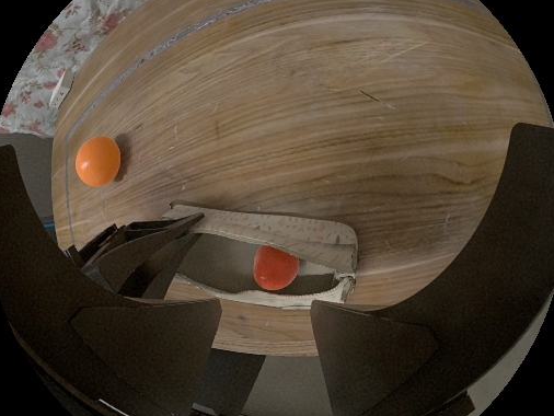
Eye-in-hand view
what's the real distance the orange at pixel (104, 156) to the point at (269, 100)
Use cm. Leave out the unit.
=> 22.6
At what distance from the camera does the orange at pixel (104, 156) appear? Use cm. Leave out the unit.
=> 19.1
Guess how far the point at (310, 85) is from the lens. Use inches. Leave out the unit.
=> 6.7
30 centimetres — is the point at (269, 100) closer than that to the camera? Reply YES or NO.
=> YES
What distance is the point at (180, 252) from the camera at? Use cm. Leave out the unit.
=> 14.8
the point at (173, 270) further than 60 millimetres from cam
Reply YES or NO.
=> YES
